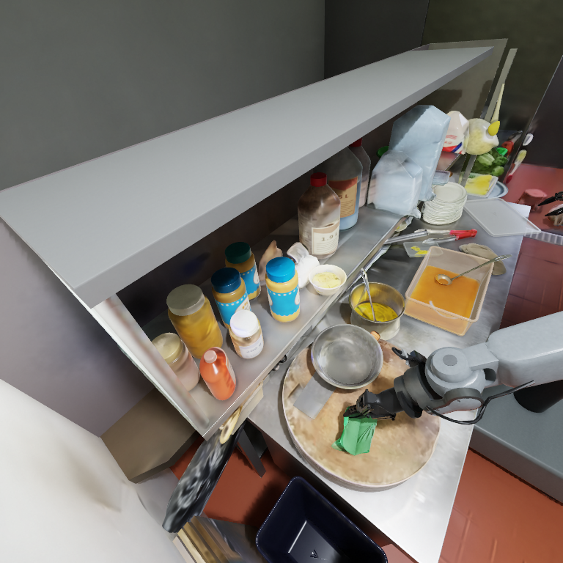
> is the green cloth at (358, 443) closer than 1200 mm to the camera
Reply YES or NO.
YES
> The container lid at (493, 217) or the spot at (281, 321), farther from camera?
container lid at (493, 217)
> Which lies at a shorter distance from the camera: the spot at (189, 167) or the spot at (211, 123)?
spot at (189, 167)
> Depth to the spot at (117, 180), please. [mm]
442
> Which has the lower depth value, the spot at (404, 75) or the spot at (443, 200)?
spot at (404, 75)
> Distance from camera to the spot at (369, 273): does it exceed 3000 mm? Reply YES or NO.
NO
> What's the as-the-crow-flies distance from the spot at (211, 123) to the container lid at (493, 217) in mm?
1556
